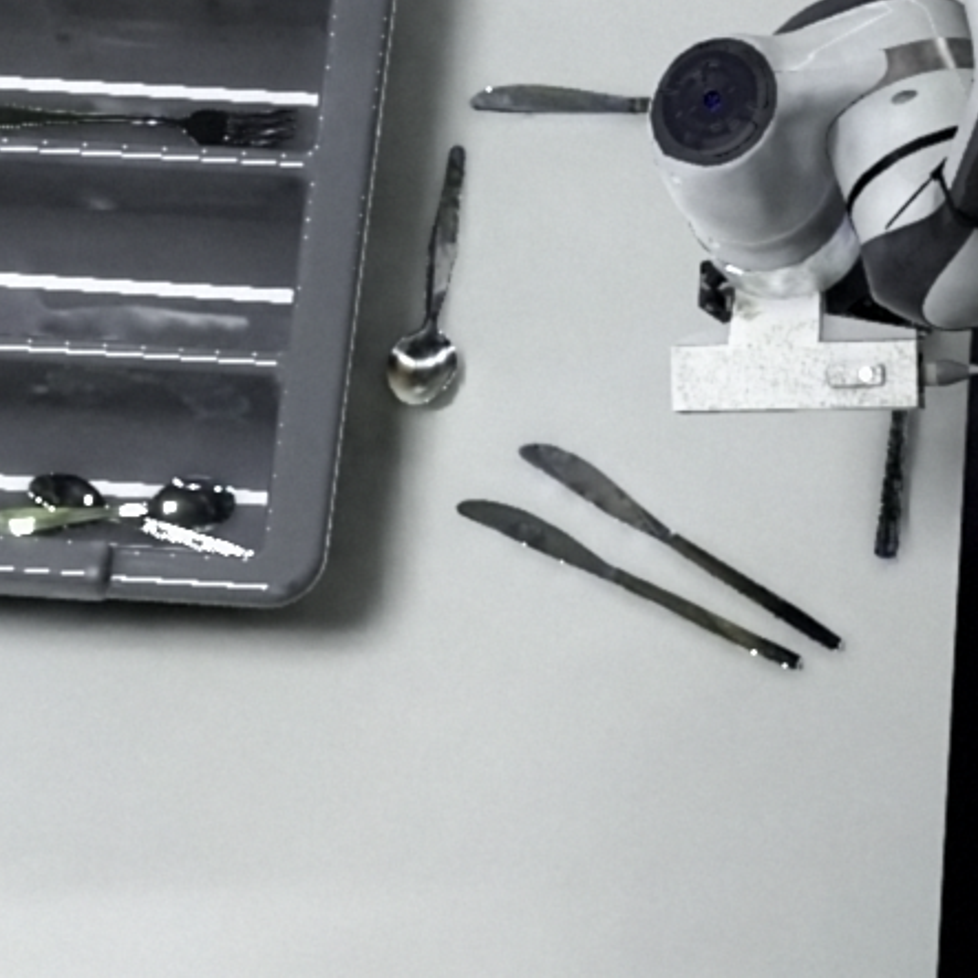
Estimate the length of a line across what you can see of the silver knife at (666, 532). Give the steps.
Physical size ≈ 21.3 cm
Edge pixels: (529, 443), (840, 646)
Size in pixels = √((840 − 529)² + (646 − 443)²) = 371 px
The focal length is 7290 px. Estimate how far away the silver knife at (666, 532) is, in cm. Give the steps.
Depth = focal length × physical size / size in pixels = 7290 × 21.3 / 371 = 418.5 cm
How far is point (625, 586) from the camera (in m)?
4.037
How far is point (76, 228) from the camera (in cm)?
414.8
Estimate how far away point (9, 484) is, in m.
4.105
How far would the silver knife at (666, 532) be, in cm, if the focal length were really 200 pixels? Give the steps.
Depth = focal length × physical size / size in pixels = 200 × 21.3 / 371 = 11.5 cm
